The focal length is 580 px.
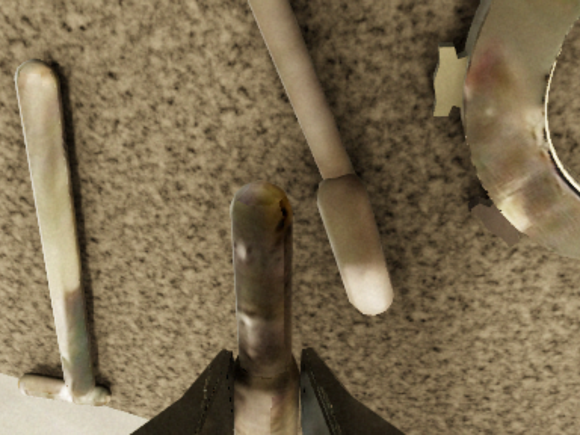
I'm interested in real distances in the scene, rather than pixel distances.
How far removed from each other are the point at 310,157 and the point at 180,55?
0.155 feet

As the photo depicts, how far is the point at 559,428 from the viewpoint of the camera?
224mm

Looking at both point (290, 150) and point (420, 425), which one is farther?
point (420, 425)

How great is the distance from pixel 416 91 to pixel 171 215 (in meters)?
0.09

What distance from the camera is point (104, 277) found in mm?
212

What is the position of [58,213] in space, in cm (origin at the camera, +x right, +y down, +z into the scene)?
(-7.5, -0.1, 18.4)

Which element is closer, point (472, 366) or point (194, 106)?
point (194, 106)

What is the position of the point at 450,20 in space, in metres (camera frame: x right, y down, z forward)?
(0.040, -0.049, 0.145)

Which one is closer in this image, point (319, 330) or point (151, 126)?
point (151, 126)

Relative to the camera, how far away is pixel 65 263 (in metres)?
0.20

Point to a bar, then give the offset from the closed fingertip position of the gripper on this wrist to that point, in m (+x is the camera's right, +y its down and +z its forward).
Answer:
(38, 107), offset (-0.065, -0.062, 0.020)

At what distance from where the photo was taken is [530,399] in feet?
0.71

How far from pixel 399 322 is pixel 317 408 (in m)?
0.10

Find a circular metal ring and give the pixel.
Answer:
(536, 194)

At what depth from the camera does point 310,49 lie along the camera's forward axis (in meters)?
0.15

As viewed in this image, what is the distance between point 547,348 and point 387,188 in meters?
0.08

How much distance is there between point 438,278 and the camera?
192 mm

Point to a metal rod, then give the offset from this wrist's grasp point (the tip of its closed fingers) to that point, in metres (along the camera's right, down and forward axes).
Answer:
[277, 378], offset (0.003, 0.006, -0.008)

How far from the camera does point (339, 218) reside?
16.3 cm

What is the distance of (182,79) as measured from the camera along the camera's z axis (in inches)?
6.45
